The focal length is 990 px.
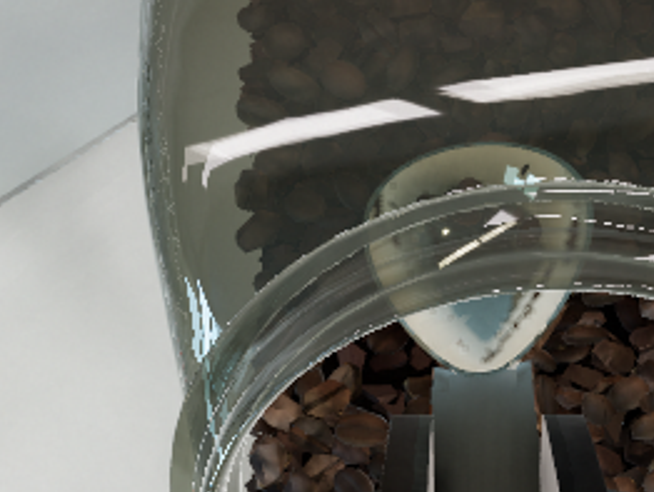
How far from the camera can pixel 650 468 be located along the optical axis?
0.21 metres

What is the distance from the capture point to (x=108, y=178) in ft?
1.18

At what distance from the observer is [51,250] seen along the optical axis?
354mm

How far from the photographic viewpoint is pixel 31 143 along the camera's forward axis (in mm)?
349

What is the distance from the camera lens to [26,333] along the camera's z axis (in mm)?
345

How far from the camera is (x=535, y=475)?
0.575 feet

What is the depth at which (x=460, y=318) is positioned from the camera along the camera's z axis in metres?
0.23

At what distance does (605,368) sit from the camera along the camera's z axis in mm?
224

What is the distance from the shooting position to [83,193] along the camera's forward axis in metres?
0.36
